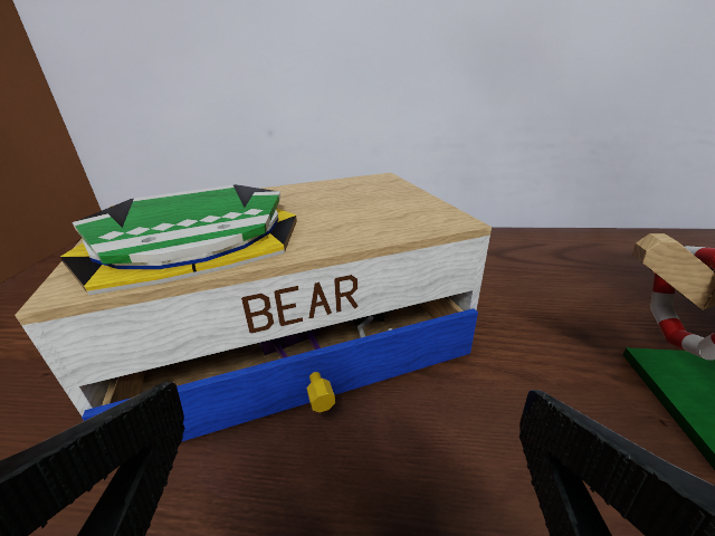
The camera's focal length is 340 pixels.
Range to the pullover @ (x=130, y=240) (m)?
0.224 m.
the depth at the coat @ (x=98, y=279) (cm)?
20.4 cm.
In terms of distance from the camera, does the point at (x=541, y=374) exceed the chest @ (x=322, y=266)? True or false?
True.
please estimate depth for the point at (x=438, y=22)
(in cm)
47.3 cm.
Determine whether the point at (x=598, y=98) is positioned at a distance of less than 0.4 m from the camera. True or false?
False.
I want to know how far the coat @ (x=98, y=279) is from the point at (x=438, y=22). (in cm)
51.7 cm.
